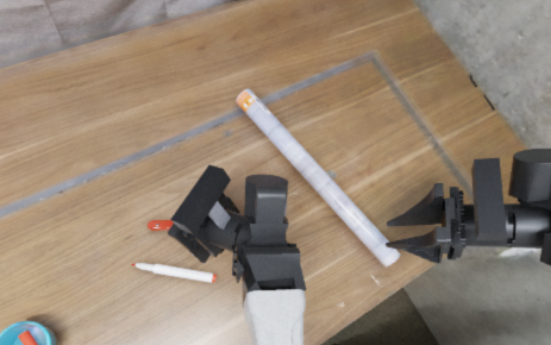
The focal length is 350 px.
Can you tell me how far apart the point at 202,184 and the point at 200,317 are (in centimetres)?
26.1

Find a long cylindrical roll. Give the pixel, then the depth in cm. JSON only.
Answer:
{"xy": [248, 106], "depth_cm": 71.5}

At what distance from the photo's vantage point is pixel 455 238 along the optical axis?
41.6 cm

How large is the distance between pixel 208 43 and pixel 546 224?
27.63 inches

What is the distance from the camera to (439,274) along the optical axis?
130.3 centimetres

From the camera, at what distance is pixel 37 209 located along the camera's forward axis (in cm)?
58.7

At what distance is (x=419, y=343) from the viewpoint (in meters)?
1.466

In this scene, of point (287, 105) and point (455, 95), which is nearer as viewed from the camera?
point (287, 105)

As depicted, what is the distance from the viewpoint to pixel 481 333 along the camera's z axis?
1221 millimetres

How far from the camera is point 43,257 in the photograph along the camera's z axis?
0.558m

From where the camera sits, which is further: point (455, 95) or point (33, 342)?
point (455, 95)

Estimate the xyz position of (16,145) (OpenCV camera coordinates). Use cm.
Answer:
(-46.2, -4.4, 62.6)

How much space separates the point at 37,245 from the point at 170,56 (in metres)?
0.451

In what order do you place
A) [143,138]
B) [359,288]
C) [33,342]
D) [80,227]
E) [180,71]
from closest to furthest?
[33,342]
[80,227]
[359,288]
[143,138]
[180,71]

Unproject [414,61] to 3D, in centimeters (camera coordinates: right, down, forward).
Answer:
(34.8, -27.2, 90.2)

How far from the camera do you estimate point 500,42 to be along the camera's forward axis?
840mm

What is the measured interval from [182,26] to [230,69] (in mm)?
144

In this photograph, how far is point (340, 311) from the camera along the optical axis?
61.3cm
